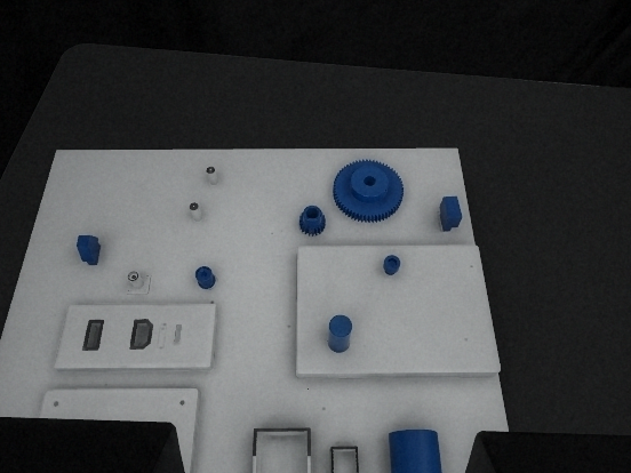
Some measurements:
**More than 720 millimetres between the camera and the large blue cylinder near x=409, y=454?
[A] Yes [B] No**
[B] No

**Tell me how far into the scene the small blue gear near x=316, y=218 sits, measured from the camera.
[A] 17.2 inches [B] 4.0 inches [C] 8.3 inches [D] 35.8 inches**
[A] 17.2 inches

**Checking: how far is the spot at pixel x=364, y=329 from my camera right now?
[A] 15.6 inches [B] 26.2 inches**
[A] 15.6 inches

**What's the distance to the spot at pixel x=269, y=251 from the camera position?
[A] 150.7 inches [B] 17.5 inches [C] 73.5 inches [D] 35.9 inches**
[B] 17.5 inches

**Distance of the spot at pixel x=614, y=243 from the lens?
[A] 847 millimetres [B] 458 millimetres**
[B] 458 millimetres

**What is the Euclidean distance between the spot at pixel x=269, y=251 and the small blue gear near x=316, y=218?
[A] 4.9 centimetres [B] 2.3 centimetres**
[A] 4.9 centimetres

